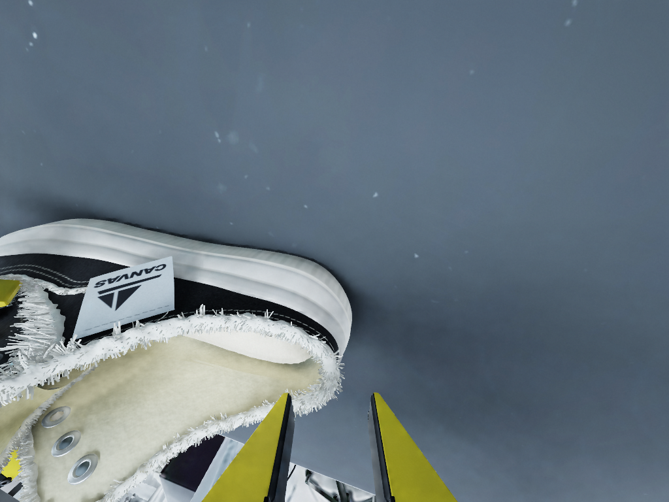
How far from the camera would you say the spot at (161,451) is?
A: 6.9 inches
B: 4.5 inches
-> B
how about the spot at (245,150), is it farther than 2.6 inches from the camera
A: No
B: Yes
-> B
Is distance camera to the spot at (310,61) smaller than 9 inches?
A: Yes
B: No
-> A
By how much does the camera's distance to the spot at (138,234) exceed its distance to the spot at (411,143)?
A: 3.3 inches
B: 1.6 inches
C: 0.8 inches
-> B
